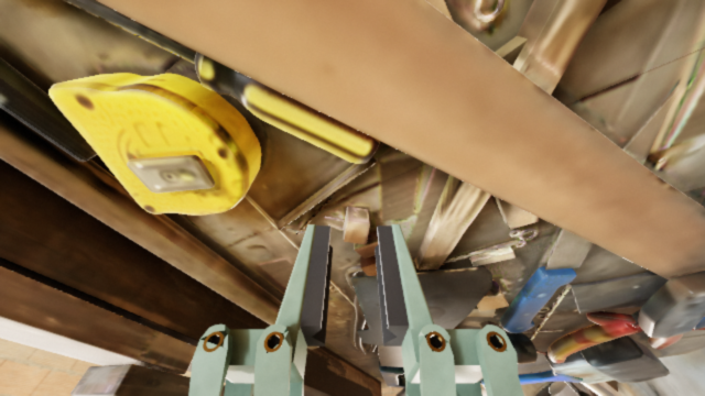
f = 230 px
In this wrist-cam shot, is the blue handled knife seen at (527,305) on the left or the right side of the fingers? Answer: right
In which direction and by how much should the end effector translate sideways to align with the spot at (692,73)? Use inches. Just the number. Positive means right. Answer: 5
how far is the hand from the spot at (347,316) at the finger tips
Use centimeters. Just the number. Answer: 15
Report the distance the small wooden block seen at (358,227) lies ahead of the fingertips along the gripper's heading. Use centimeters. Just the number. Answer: 1
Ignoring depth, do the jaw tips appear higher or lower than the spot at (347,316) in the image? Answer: Higher
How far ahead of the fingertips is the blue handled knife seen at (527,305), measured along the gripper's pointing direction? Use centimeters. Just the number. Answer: 1
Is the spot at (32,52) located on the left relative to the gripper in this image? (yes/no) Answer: Yes
